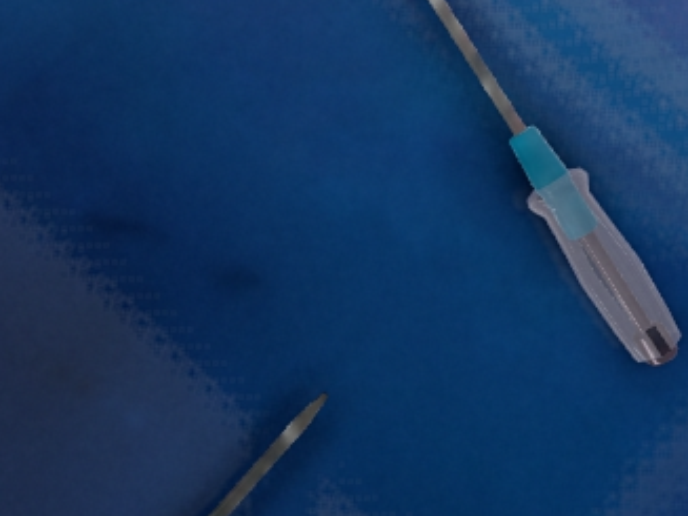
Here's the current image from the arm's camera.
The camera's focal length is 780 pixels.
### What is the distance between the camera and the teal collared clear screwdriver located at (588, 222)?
I'd say 6.2 inches.

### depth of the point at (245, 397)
Roughly 6.9 inches.

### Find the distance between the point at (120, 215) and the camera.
6.8 inches.

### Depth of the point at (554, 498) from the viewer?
About 7.0 inches from the camera.

